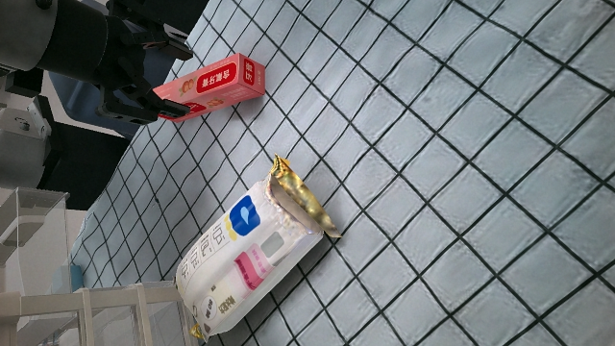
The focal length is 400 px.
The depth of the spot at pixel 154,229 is 587 millimetres.
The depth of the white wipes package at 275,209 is 377 millimetres.
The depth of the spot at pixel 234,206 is 416 millimetres.
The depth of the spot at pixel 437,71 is 355 millimetres.
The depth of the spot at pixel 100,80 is 413 millimetres.
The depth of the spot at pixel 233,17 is 552 millimetres.
